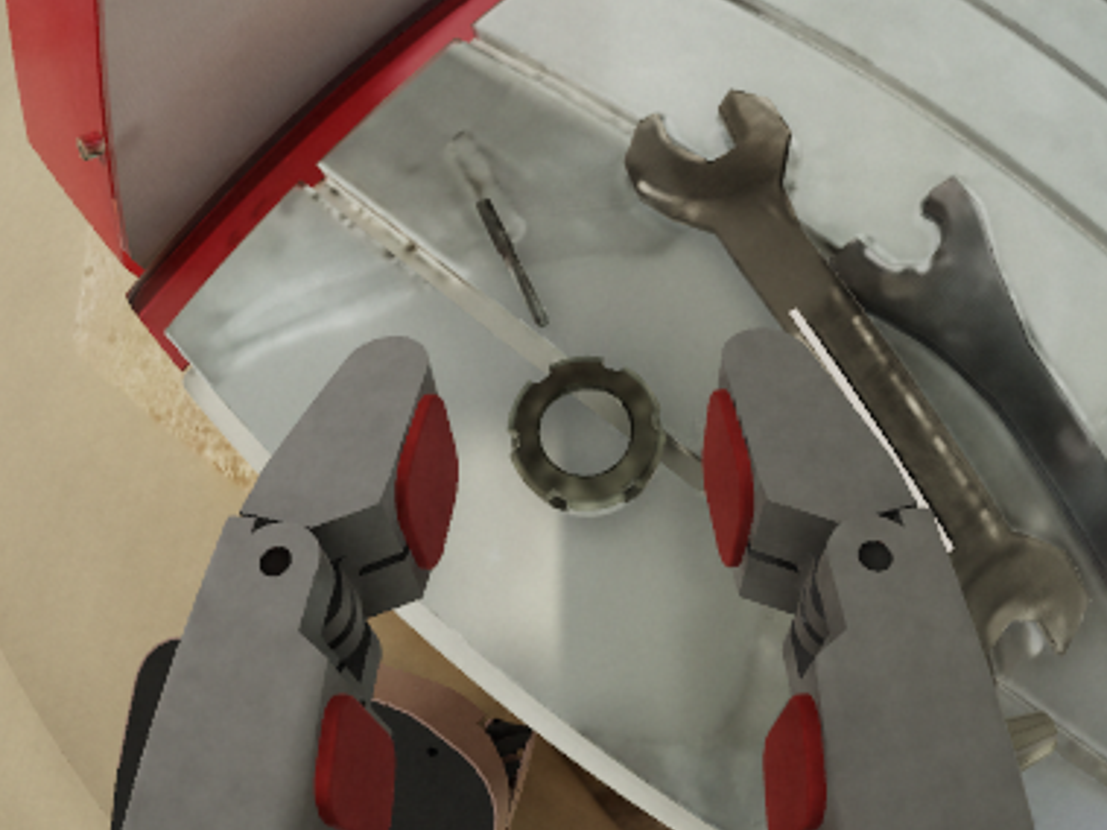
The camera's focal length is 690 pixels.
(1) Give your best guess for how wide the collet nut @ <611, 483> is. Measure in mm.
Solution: 43
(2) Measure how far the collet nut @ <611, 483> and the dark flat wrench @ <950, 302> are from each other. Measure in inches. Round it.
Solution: 5
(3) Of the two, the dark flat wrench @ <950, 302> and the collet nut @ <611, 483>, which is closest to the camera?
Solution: collet nut
